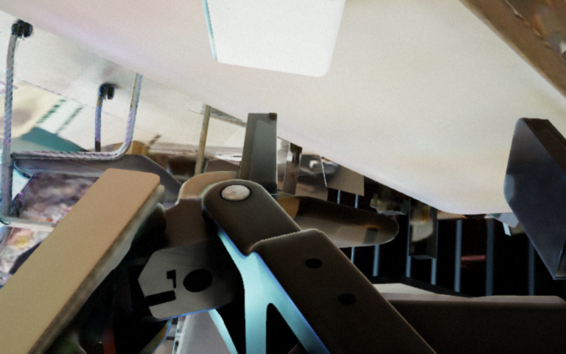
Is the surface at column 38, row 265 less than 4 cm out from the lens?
no
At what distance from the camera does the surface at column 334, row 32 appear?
~18.7 cm
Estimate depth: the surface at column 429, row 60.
~25.0 cm
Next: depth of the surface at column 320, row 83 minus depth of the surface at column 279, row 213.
~16.7 cm
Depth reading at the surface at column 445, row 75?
~26.1 cm
